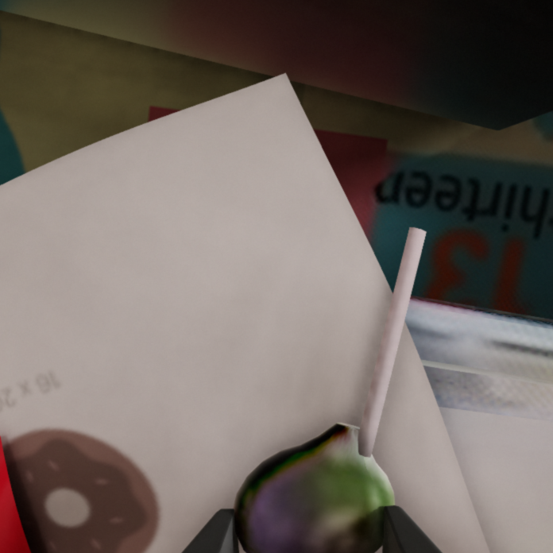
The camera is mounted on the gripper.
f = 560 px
| the lollipop @ <313, 524> z distance from camera (centimetres) | 10 |
| the point at <304, 538> depth (from camera) (centimetres) | 10 |
| measured distance the point at <210, 210> to the lollipop @ <313, 524> (centimetres) | 7 |
| nearer to lens (the point at <287, 489> / the point at <551, 87>) | point at <287, 489> |
